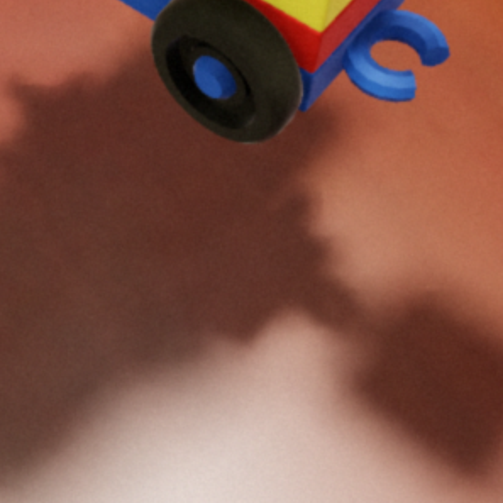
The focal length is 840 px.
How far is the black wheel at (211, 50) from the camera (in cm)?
13.3
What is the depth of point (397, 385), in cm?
21.7
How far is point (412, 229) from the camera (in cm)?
23.4
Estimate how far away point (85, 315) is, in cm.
22.8
